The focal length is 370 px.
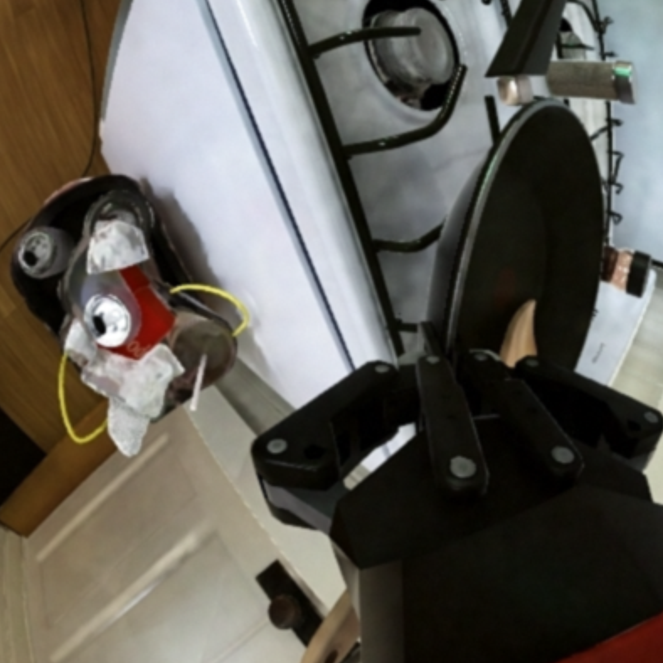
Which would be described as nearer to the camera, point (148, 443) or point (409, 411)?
point (409, 411)

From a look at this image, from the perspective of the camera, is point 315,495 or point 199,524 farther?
point 199,524

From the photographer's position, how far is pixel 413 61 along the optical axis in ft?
0.62

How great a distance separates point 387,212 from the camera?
23.9 cm

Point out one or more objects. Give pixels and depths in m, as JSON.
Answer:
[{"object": "wooden spatula", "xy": [339, 633], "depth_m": 0.081}, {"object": "frying pan", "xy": [512, 201], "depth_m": 0.221}, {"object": "drink can", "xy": [123, 313], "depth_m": 0.320}, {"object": "discarded cup", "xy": [196, 355], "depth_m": 0.415}, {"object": "used tissue", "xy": [128, 392], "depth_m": 0.324}, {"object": "stove grate", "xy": [308, 63], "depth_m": 0.145}]

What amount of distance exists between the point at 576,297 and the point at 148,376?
0.43 metres

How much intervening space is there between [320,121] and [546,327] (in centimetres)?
26.7

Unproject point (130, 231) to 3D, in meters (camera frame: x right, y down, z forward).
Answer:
(-0.191, -0.098, 0.304)

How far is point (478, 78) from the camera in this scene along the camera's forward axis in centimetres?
24.7

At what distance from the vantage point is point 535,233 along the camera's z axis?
256 mm

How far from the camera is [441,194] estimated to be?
265 millimetres

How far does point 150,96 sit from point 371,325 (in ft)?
0.91

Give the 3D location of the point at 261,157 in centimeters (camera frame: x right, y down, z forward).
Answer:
(-3.9, -9.6, 18.4)

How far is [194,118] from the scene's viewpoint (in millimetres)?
211

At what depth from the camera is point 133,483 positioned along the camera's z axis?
857 millimetres

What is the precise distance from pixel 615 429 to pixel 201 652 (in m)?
0.73

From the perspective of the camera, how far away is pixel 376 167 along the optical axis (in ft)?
0.73
